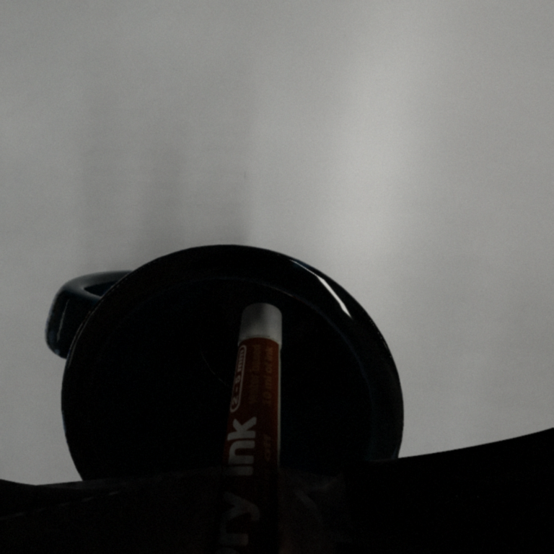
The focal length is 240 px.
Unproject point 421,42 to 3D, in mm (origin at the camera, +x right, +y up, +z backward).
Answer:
(85, 138, -143)

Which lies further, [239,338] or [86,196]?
[86,196]

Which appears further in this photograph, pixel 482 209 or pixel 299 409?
pixel 482 209

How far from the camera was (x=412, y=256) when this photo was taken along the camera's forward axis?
0.155 meters

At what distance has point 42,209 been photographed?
0.534 ft

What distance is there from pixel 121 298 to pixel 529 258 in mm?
219

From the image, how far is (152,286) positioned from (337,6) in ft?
0.630

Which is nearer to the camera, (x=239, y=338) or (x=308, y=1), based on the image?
(x=239, y=338)

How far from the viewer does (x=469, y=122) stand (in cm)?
14.6

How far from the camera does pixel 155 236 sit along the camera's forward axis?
16.1 centimetres

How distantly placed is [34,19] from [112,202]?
119 millimetres

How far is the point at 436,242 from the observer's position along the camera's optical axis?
154 mm

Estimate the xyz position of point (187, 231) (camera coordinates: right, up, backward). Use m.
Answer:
(-0.058, 0.030, -0.160)

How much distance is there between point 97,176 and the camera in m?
0.159

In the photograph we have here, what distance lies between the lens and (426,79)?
0.476 ft

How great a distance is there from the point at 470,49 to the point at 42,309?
318 millimetres

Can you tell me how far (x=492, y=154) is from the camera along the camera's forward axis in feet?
0.484
